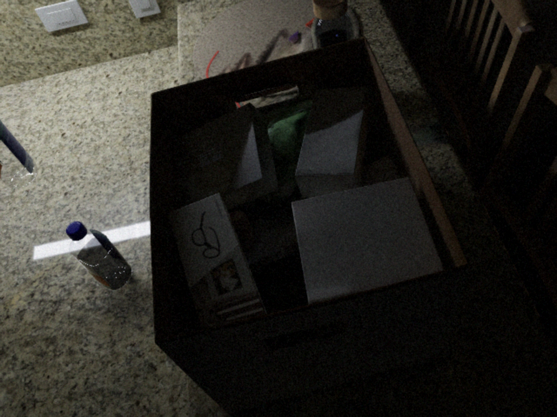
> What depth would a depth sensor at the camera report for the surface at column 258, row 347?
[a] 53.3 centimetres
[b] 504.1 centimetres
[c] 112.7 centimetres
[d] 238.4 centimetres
a
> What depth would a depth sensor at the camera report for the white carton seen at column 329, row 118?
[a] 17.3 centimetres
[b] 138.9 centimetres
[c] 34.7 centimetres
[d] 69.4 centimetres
d
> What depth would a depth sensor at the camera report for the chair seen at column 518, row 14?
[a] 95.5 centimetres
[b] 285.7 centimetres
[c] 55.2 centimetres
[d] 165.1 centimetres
a
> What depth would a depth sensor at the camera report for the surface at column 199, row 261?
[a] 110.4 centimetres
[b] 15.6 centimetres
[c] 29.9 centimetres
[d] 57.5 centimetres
d
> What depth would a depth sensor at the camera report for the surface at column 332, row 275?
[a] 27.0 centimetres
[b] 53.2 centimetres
b
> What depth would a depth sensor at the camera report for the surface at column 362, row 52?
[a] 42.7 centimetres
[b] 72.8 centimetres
b
